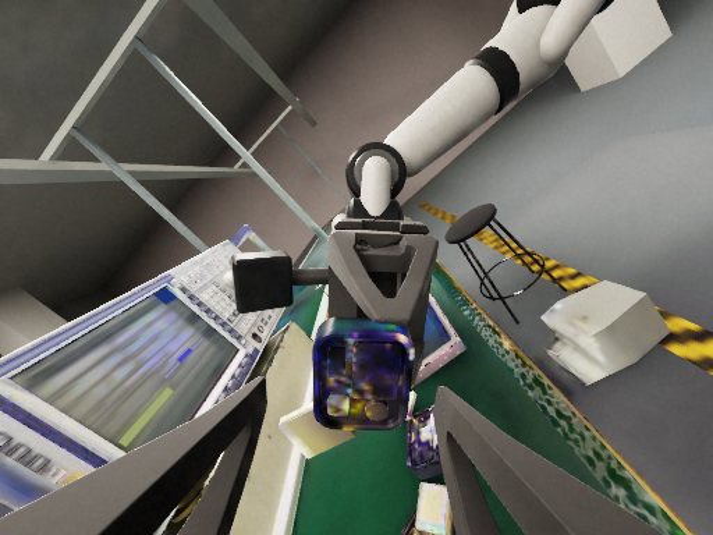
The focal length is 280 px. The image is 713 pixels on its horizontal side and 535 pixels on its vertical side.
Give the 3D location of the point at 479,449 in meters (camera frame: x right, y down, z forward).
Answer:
(0.031, 0.046, 0.072)

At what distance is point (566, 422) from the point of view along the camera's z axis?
17.8 centimetres

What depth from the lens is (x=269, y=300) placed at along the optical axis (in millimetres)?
212

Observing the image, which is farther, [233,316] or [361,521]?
[233,316]

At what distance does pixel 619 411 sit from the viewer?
0.774 m

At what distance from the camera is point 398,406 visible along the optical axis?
0.121m

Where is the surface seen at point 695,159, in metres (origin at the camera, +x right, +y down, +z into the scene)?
(1.471, -0.468, 1.223)

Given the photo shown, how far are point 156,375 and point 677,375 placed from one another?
1156mm

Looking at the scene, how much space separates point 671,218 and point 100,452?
5.581ft

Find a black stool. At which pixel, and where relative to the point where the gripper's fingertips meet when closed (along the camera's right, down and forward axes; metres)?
(464, 222), offset (0.477, -0.248, 1.133)

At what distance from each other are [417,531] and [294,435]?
0.125 meters

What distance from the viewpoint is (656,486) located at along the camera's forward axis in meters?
0.630

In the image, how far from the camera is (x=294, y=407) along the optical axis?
41.4 centimetres

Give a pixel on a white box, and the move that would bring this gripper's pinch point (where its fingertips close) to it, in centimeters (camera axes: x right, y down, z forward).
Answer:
(588, 337), offset (67.7, 15.6, 71.4)

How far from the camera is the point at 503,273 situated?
1581 mm

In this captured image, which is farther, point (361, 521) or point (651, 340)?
point (651, 340)

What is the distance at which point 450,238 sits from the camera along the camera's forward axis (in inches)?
47.88

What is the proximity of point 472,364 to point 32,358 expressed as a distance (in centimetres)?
36.0

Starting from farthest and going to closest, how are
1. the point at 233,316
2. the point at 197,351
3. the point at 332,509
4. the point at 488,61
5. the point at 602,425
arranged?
the point at 602,425 → the point at 233,316 → the point at 197,351 → the point at 488,61 → the point at 332,509
